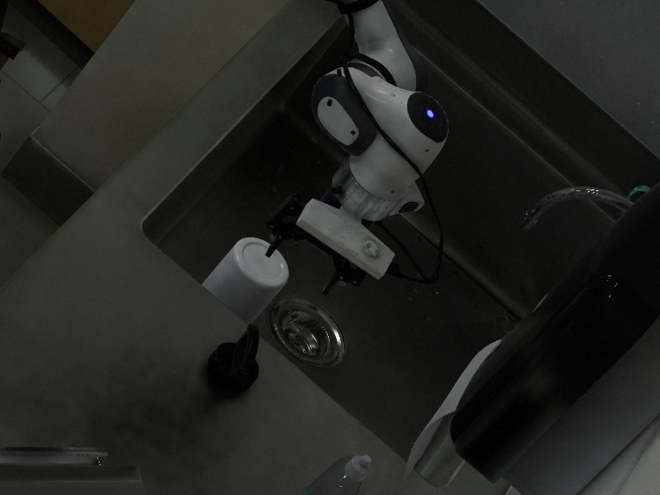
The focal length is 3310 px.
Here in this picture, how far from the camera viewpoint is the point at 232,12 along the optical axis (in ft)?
17.72

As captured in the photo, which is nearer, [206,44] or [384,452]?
[384,452]

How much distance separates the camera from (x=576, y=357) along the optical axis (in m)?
4.12

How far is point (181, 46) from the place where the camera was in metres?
5.47

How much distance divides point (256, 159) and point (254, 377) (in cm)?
79.9

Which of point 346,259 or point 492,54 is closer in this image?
point 346,259

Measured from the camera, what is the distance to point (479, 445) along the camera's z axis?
4248 millimetres

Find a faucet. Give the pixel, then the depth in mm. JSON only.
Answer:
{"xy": [594, 194], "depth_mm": 4684}

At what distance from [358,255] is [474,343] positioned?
0.93m

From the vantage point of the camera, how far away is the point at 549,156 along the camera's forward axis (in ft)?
17.06

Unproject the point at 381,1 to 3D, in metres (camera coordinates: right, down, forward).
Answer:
(0.067, -0.325, 4.365)

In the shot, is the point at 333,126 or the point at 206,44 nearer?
the point at 333,126

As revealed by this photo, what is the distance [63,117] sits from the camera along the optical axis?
5641 mm

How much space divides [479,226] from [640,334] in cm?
122.8

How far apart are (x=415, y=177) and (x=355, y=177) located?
80 millimetres

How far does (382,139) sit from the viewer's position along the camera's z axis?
4.28 m

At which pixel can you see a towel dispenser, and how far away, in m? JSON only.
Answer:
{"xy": [552, 424], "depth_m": 4.187}

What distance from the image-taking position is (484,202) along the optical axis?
5260 mm

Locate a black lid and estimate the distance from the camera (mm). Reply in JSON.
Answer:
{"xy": [232, 369], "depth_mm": 4453}

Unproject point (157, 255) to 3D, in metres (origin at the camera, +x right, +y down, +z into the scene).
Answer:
(-0.237, 0.011, 4.550)
